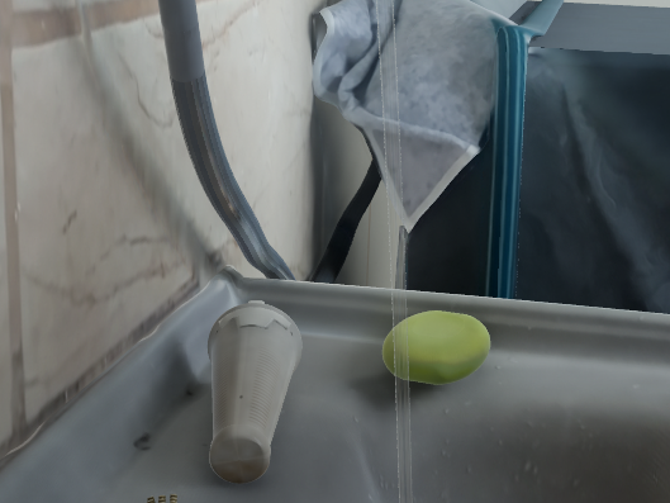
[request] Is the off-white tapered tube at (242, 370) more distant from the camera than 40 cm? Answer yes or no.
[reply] Yes.
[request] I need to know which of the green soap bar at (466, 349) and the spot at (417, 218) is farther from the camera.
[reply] The spot at (417, 218).
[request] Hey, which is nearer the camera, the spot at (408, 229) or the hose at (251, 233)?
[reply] The hose at (251, 233).
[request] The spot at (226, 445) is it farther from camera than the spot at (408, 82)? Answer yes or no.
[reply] No.
